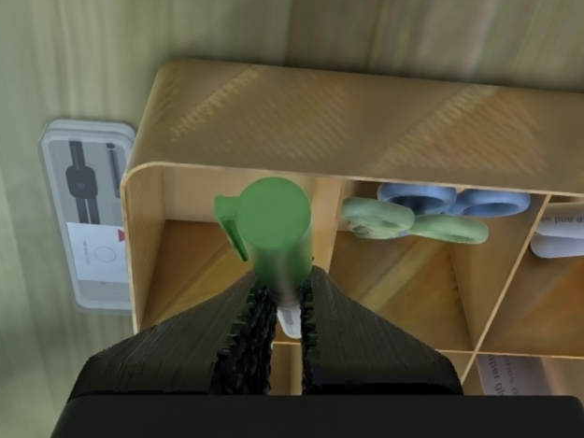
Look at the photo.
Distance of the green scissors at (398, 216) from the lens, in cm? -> 25.6 centimeters.
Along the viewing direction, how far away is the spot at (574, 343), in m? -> The depth is 0.341 meters.
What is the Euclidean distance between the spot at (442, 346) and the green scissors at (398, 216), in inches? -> Just about 4.1 inches.
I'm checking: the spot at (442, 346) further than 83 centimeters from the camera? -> No.
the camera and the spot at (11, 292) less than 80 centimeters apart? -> Yes.
